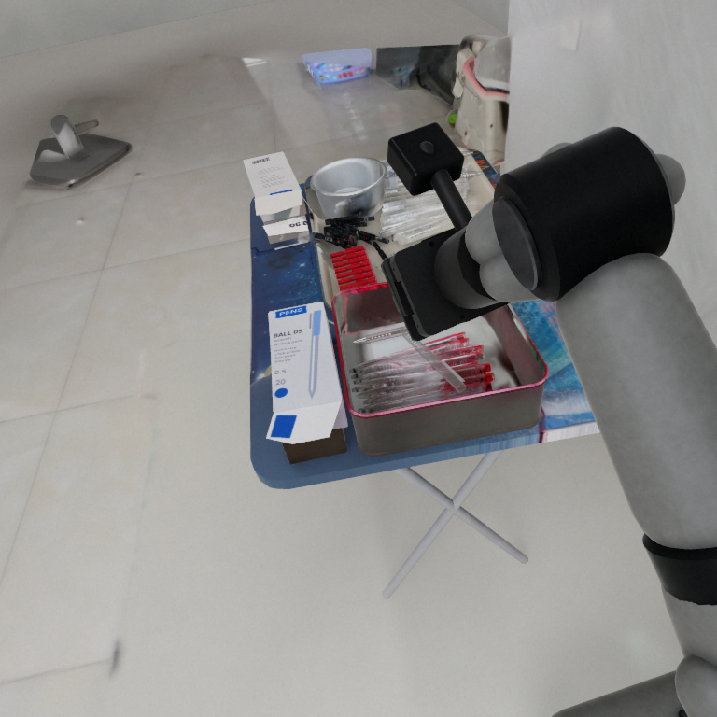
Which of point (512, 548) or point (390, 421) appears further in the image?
point (512, 548)

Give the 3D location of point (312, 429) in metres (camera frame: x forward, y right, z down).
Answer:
(0.448, -0.039, 0.060)

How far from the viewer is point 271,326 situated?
1.759ft

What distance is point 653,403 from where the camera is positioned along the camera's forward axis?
0.220 metres

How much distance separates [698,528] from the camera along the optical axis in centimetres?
21.6

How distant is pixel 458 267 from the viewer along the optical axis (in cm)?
34.5

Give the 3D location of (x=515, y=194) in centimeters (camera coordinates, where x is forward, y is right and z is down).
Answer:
(23.1, 6.8, -7.1)

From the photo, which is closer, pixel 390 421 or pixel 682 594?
pixel 682 594

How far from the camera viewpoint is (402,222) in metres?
0.748

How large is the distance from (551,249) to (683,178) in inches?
2.90

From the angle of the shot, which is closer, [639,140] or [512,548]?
[639,140]

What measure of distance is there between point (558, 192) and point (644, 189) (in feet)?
0.110

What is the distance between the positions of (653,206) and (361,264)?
495 millimetres

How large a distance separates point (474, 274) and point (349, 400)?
0.172 meters

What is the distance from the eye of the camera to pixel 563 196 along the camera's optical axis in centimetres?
22.0

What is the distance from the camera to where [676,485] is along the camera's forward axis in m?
0.219

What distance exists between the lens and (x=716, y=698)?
8.50 inches
